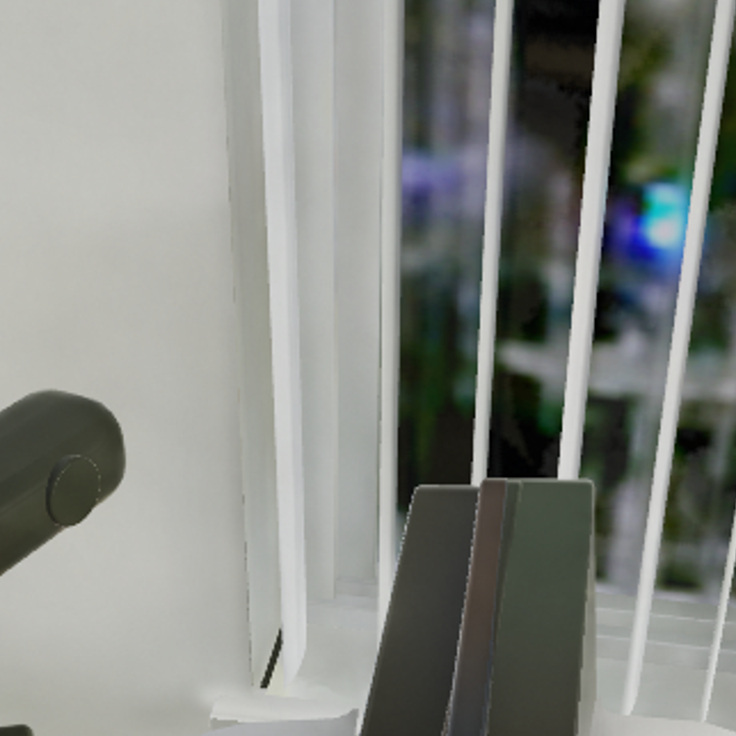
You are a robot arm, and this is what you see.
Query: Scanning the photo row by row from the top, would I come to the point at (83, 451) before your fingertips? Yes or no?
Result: yes
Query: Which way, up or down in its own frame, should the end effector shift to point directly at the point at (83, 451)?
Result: down
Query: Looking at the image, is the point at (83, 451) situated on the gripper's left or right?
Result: left
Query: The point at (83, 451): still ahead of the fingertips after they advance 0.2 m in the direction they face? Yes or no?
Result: yes
